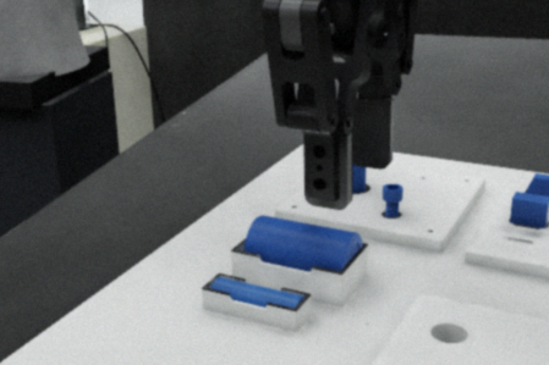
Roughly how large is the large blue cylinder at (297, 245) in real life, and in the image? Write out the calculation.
True size ≈ 5.9 cm
Endpoints: (247, 236), (353, 255)
Size in pixels = √((353 − 247)² + (255 − 236)²) = 108 px
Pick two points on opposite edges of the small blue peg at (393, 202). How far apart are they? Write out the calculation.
True size ≈ 2.1 cm
Endpoints: (393, 184), (393, 217)
Size in pixels = 217 − 184 = 33 px
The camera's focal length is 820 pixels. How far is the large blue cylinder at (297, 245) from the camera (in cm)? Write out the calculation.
Depth = focal length × true size / size in pixels = 820 × 5.9 / 108 = 44.8 cm
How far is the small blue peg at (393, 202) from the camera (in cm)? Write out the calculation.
Depth = focal length × true size / size in pixels = 820 × 2.1 / 33 = 52.2 cm
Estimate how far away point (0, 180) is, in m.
0.882
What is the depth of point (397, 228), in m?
0.499
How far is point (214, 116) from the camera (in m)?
0.778
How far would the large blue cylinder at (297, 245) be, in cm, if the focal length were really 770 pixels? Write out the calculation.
Depth = focal length × true size / size in pixels = 770 × 5.9 / 108 = 42.1 cm
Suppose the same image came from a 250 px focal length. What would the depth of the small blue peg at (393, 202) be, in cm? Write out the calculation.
Depth = focal length × true size / size in pixels = 250 × 2.1 / 33 = 15.9 cm
